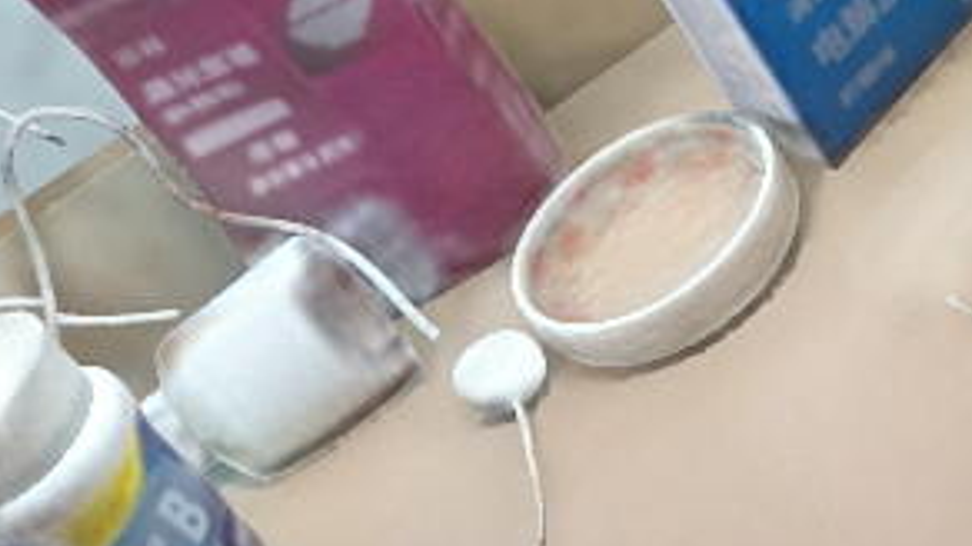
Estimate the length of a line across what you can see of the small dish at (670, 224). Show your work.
Physical size ≈ 9.2 cm
Opposite edges: (536, 332), (778, 150)
Size in the image = √((778 - 536)² + (332 - 150)²) = 303 px
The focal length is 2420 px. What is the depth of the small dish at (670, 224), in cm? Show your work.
Depth = focal length · physical size / size in the image = 2420 · 9.2 / 303 = 73.5 cm
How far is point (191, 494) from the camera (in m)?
0.713
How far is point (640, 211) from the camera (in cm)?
77.0
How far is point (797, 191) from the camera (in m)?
0.747
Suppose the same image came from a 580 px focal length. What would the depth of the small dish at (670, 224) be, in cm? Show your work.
Depth = focal length · physical size / size in the image = 580 · 9.2 / 303 = 17.6 cm
